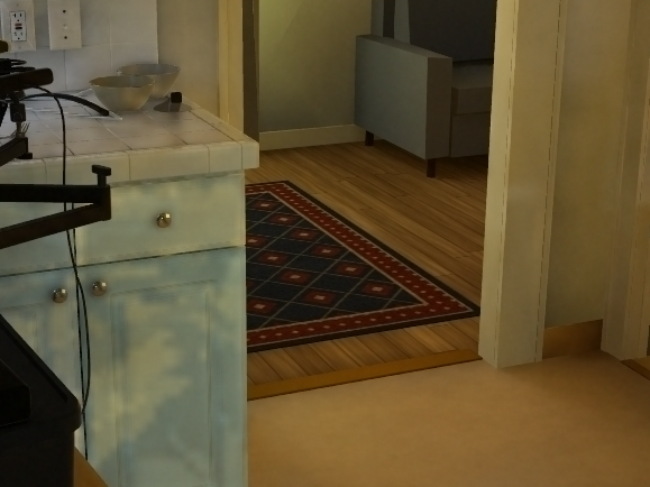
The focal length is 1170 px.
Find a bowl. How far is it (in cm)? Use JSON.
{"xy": [124, 97], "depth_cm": 253.3}
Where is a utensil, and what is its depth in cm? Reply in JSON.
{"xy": [166, 107], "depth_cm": 259.9}
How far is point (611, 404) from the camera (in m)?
3.241
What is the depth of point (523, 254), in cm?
338.3
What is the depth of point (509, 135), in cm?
325.9
